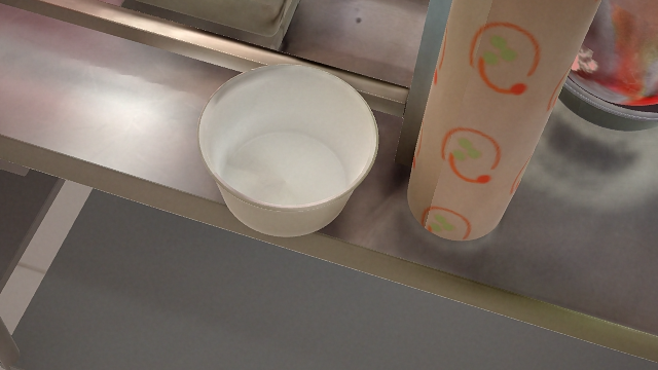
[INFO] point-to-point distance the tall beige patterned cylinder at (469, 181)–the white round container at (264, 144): 205 mm
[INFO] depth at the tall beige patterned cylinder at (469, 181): 664 mm
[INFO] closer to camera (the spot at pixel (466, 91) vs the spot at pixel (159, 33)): The spot at pixel (466, 91)
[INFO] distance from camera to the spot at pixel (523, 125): 609 mm
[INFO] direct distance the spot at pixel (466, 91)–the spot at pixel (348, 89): 165 mm
